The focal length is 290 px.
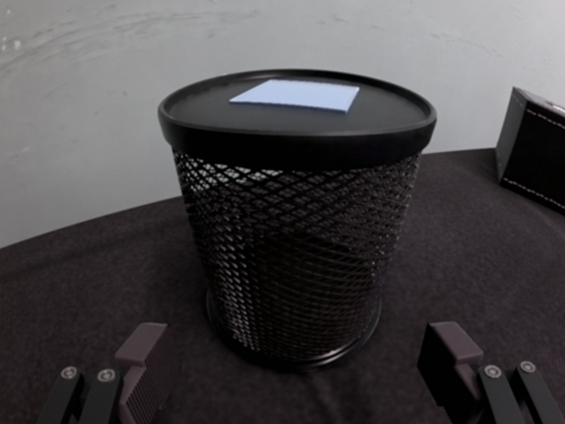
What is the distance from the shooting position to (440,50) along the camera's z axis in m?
0.489

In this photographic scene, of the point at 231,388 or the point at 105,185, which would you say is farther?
the point at 105,185

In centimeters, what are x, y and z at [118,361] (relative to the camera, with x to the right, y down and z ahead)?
(-4.0, 3.4, 5.5)

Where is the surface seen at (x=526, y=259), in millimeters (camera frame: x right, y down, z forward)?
(176, 30, 156)

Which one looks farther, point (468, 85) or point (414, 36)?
point (468, 85)

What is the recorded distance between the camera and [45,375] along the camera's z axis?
0.096 meters

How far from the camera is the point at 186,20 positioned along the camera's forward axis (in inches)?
13.75

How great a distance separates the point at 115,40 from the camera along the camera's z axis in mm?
328

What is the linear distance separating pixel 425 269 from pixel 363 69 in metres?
0.443

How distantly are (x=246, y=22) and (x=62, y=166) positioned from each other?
379mm

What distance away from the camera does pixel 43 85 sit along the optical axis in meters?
0.315

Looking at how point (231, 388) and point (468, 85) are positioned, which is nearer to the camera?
point (231, 388)

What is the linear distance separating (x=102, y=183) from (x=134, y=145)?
9.2 centimetres

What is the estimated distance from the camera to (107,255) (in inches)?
6.61

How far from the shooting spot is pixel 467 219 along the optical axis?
19.4 centimetres

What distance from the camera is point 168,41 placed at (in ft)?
1.178

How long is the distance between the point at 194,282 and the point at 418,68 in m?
0.586
